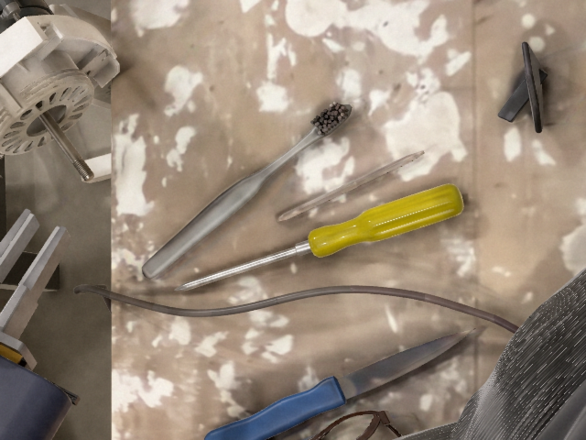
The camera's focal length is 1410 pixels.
Out of the spot at pixel (x=39, y=306) and the yellow handled screwdriver at (x=416, y=210), which is closer in?
1: the spot at pixel (x=39, y=306) 2: the yellow handled screwdriver at (x=416, y=210)
2
Next: the spot at pixel (x=16, y=189) or the grey toothbrush at (x=161, y=260), which is closer to the camera?
1: the spot at pixel (x=16, y=189) 2: the grey toothbrush at (x=161, y=260)
2
Depth estimate for the grey-brown cable at (x=352, y=289), please.
1: 0.648 metres 2: 0.960 metres
2
Which sits closer to the camera, the blue handled knife at (x=285, y=413) or the spot at pixel (x=17, y=434), in this frame?
1: the spot at pixel (x=17, y=434) 2: the blue handled knife at (x=285, y=413)
1
Could you tell me how far apart the grey-brown cable at (x=352, y=289) and the spot at pixel (x=39, y=306) really are?
1: 0.669 metres 2: 1.084 metres
2
depth of the spot at pixel (x=437, y=326)
1: 2.805 metres 2: 4.703 metres 3: 1.673 metres 4: 0.998 metres
4
